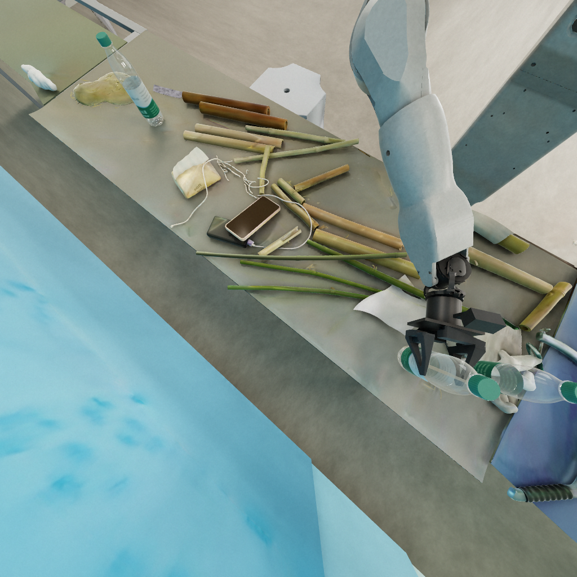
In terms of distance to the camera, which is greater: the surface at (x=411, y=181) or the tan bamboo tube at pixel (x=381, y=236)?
the tan bamboo tube at pixel (x=381, y=236)
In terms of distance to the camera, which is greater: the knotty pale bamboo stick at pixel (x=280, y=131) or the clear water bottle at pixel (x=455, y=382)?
the knotty pale bamboo stick
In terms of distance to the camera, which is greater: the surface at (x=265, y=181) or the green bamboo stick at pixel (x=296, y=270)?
the surface at (x=265, y=181)
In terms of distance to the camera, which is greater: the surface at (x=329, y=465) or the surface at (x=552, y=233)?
the surface at (x=552, y=233)
